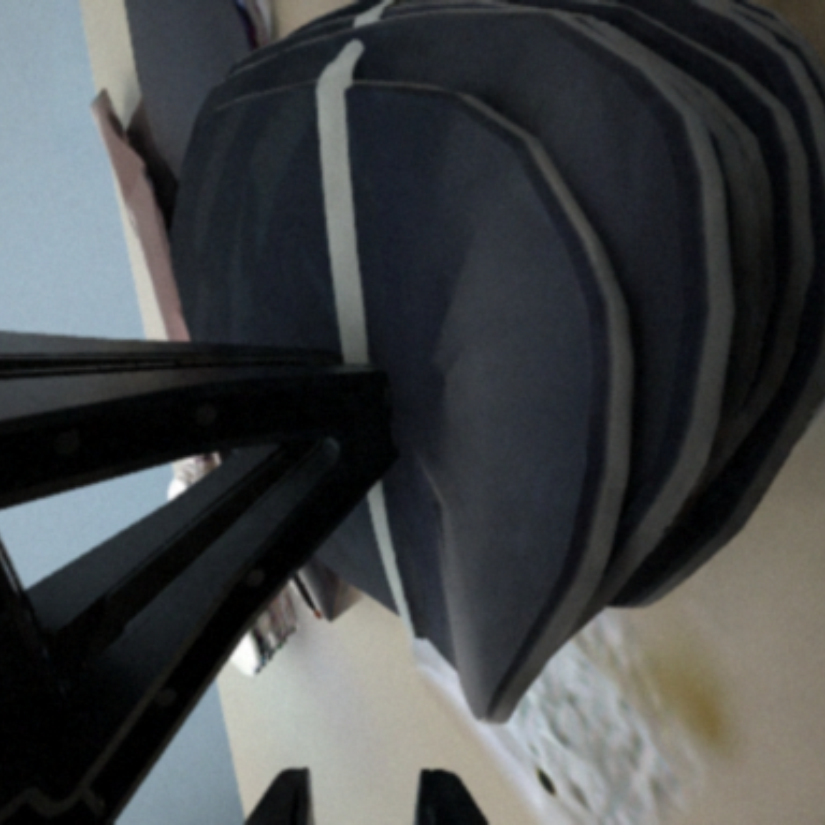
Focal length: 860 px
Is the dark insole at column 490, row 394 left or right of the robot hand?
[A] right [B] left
A
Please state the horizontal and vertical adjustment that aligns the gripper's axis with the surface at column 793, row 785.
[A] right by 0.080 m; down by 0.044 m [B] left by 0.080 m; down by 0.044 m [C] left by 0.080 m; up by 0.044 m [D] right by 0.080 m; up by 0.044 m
A
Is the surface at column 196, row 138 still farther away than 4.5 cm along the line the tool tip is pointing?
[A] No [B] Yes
B
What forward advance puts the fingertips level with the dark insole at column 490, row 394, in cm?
0.9 cm
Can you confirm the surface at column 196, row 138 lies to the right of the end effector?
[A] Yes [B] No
B
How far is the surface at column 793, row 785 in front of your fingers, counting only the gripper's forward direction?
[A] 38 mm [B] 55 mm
B
